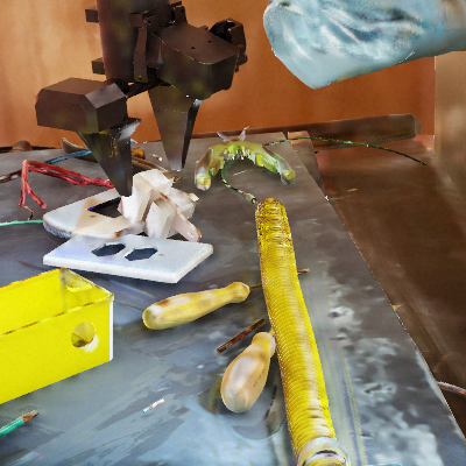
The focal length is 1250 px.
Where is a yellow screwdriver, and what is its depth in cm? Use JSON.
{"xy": [167, 313], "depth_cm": 84.4}
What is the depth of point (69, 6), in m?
1.665
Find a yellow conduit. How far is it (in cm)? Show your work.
Location: (283, 286)
Edges: (274, 333), (310, 325)
Apparent span = sqrt((310 - 274)^2 + (333 - 325)^2) = 37 px
Actual span: about 2.4 cm
Depth = focal length * actual span / apparent span = 1250 * 2.4 / 37 = 81.1 cm
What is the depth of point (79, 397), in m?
0.773
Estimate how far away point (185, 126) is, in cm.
102.3
